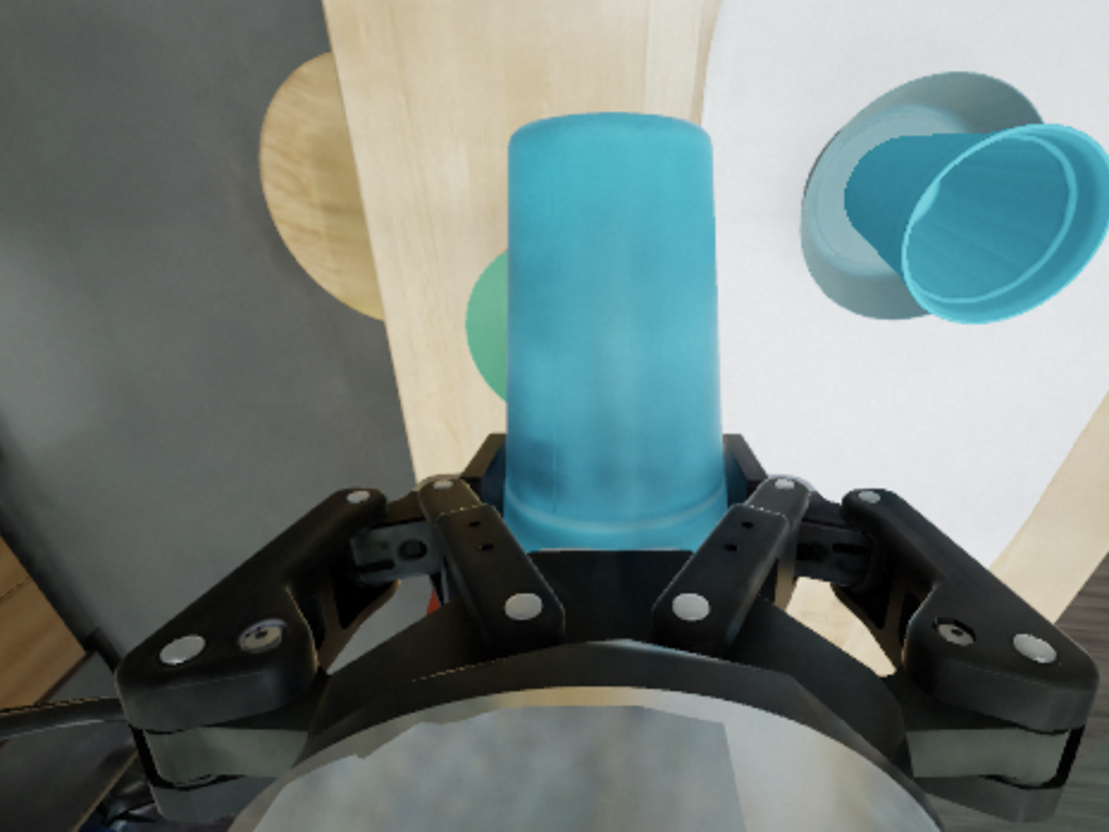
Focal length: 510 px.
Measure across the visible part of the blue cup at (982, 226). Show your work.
Physical span ≈ 7.6 cm
Endpoints: (974, 133), (992, 321)
Apparent span = √((992 - 974)² + (321 - 133)²) = 189 px
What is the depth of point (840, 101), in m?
0.28
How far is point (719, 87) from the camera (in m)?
0.28
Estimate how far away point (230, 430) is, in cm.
168.6
